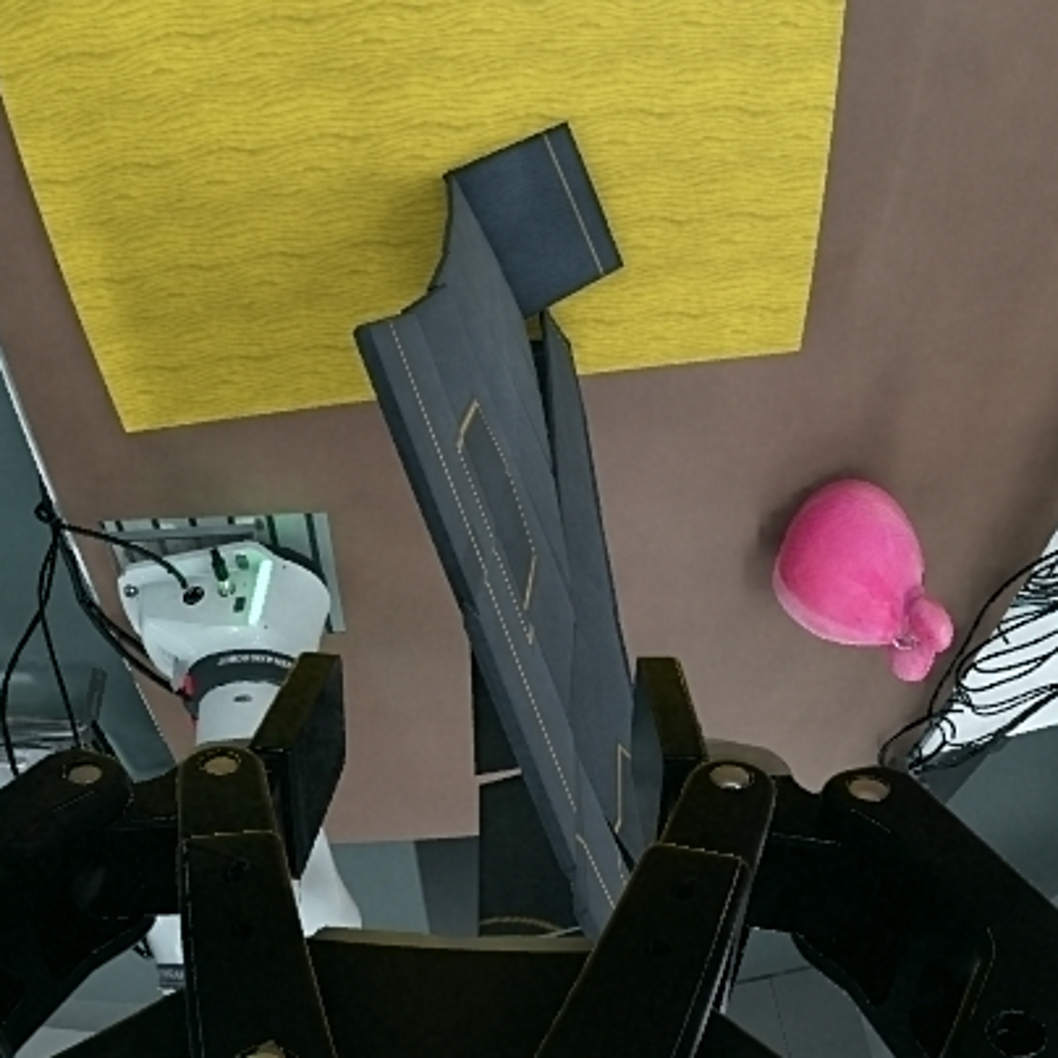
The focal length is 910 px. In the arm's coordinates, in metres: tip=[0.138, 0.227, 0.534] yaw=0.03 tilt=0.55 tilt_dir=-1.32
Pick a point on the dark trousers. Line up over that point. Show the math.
Dark trousers: at (546, 611)
Going straight down, the gripper lands at: (415, 17)
Error right in the picture: about 0.028 m
Error up in the picture: about -0.120 m
Picture right, in the arm's axes = (cos(yaw), sin(yaw)) = (cos(0.03), sin(0.03)) = (1.000, 0.030)
Picture up, in the arm's axes = (-sin(yaw), cos(yaw)) = (-0.030, 1.000)
Move = error right * picture right + error up * picture up = 0.028 * (1.000, 0.030) + (-0.120) * (-0.030, 1.000) = (0.032, -0.119) m
Target = tip + move = (0.138, 0.227) + (0.032, -0.119) = (0.170, 0.108) m
Distance to move = sqrt(0.032^2 + (-0.119)^2) = 0.123 m
Lined up before moving (within 0.02 m)? 0.123 >= 0.02, so no
